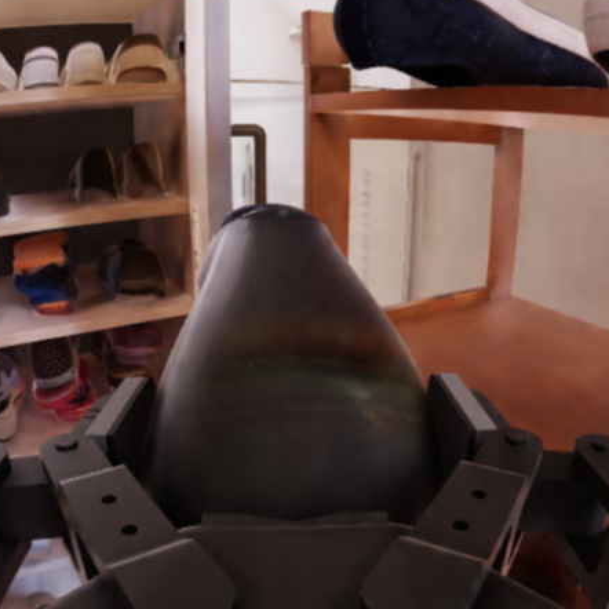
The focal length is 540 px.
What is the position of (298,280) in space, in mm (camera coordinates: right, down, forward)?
(-2, -7, 165)

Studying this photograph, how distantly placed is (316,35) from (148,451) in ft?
1.041

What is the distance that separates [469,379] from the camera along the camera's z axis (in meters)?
0.357

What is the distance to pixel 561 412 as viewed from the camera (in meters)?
0.309

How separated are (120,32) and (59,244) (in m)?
0.442

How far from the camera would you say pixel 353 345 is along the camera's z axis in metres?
0.144

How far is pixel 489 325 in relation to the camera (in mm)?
456

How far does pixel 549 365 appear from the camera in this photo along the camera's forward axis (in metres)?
0.376

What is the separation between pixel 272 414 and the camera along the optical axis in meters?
0.117

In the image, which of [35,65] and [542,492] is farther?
[35,65]

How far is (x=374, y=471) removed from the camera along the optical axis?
0.360 ft

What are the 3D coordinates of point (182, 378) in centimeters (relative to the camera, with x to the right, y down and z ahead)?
(-3.1, 1.9, 13.6)

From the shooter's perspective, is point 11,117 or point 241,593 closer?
point 241,593

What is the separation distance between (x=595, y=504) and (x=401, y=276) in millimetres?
853

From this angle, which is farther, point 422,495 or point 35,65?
point 35,65

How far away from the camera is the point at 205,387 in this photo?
0.129 m

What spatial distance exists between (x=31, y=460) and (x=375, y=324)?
0.334 ft
